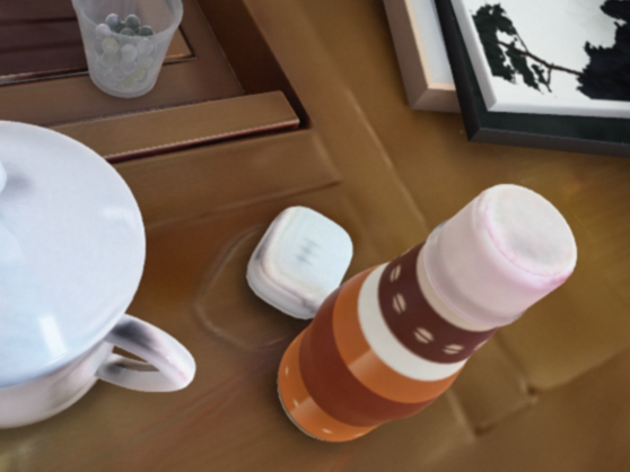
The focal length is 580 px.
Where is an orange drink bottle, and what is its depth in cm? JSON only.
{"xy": [393, 331], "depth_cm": 19.2}
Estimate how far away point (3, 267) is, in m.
0.165
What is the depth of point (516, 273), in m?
0.151
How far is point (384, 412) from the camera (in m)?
0.219
